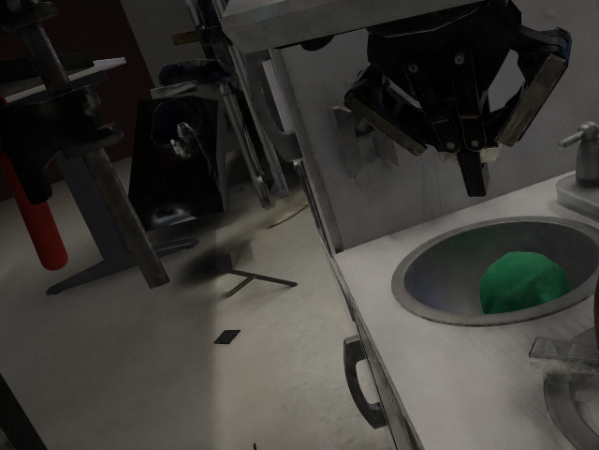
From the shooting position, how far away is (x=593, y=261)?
415 mm

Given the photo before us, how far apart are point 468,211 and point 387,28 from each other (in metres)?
0.299

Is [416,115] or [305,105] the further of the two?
[305,105]

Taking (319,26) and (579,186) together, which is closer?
(319,26)

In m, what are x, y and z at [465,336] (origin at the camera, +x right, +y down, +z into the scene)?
(0.109, 0.072, 0.360)

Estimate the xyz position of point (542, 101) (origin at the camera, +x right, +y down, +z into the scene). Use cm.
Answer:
(12.9, -6.5, 29.2)

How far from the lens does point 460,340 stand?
14.06 inches

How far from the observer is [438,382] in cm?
32.7

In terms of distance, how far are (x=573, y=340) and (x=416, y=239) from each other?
222 millimetres

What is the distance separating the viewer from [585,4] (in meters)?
0.499

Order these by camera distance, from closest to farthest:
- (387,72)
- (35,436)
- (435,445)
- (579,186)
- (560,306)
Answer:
(435,445), (387,72), (560,306), (35,436), (579,186)

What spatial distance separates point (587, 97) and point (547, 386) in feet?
1.156

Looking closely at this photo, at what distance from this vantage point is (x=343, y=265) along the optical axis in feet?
1.689

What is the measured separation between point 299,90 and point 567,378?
1.057 feet

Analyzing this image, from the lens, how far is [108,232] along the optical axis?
82.76 inches

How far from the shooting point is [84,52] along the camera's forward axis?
1.790 ft

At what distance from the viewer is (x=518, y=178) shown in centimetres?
54.4
